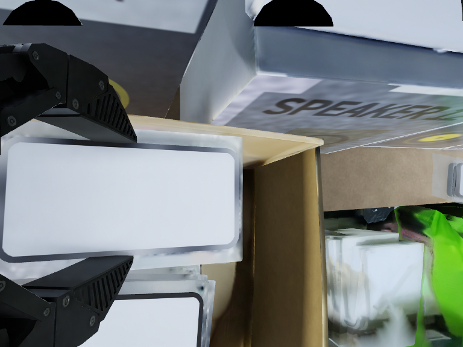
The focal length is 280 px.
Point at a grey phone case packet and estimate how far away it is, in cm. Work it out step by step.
Location: (439, 186)
Edge pixels: (447, 156), (447, 199)
Size in pixels = 199 - 156 = 43 px
Actual size: about 10.3 cm
Depth = focal length * actual size / size in pixels = 280 * 10.3 / 43 = 67.1 cm
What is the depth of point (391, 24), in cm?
16.8
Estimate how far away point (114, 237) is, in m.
0.19
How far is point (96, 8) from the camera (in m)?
0.19
